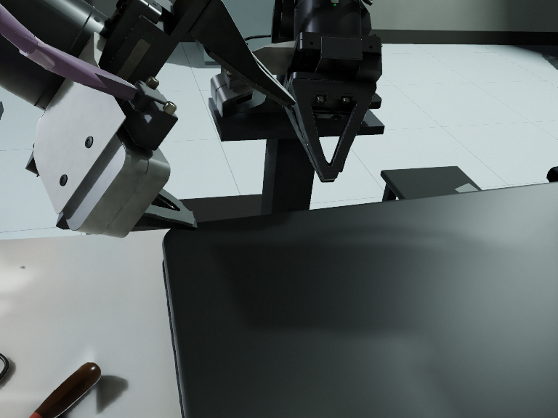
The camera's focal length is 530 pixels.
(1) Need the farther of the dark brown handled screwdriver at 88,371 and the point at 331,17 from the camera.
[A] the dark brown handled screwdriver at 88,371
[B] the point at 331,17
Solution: [B]
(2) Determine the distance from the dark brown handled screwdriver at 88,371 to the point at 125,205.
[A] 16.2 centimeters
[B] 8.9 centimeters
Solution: [A]
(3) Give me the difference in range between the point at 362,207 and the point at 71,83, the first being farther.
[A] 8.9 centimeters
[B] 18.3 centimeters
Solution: [B]
